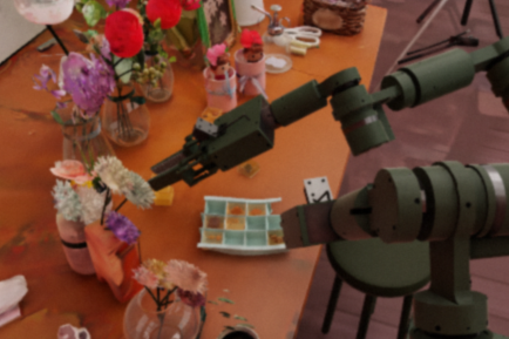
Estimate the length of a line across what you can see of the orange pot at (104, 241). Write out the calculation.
True span ≈ 6.8 cm
Opposite edges: (88, 224), (140, 231)
Span in the image = √((140 - 88)² + (231 - 224)²) = 52 px
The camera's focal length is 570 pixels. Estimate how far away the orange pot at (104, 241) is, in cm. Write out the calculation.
Depth = focal length × true span / span in the image = 570 × 6.8 / 52 = 74.5 cm
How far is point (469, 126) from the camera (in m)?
2.428
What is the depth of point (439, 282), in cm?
43.1
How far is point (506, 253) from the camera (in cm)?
43.4
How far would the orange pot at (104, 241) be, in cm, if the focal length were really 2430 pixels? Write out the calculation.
Depth = focal length × true span / span in the image = 2430 × 6.8 / 52 = 317.8 cm
